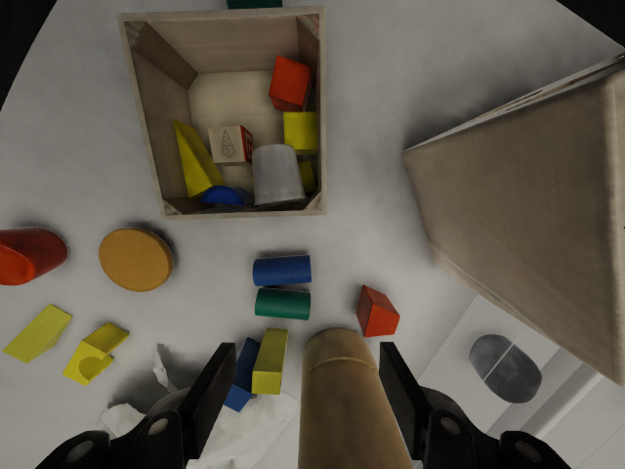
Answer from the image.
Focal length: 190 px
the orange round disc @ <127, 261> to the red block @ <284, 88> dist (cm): 23.3
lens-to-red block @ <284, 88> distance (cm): 15.6
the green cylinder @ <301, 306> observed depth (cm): 21.0
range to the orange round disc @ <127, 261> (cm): 20.4
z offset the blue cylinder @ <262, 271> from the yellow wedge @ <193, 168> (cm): 3.0
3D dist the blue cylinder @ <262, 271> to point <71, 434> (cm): 42.2
